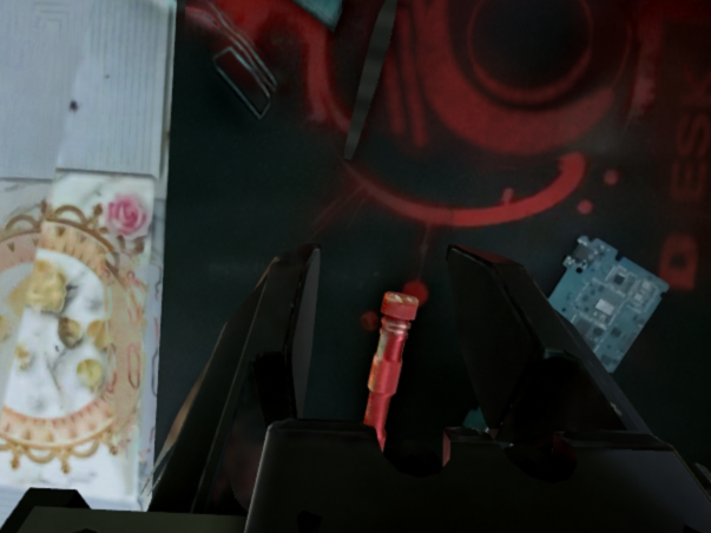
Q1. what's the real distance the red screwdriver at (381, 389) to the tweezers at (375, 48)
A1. Roughly 15.3 cm

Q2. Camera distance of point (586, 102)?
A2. Roughly 15.8 cm

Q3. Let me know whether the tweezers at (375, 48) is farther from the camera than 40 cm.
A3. No

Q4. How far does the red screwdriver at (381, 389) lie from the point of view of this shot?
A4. Roughly 15.5 cm

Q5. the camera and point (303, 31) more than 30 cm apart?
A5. No

